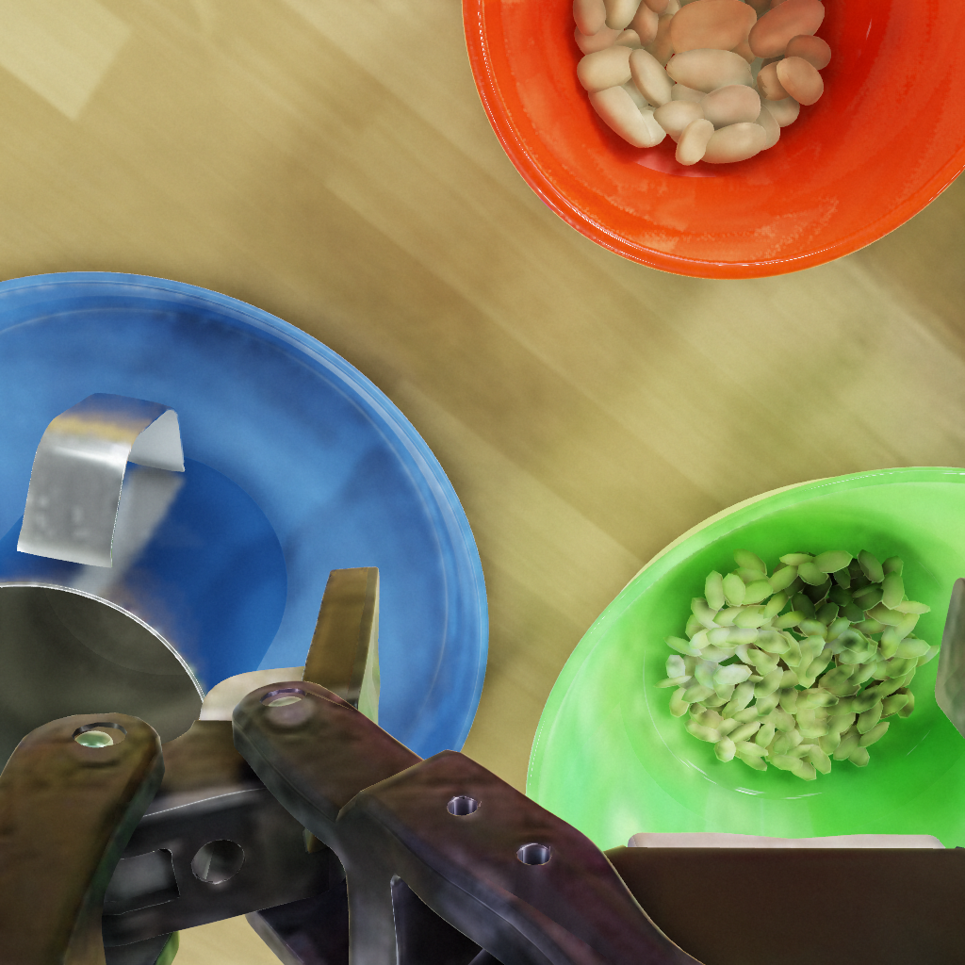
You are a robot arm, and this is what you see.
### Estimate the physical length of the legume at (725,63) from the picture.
1.9 centimetres

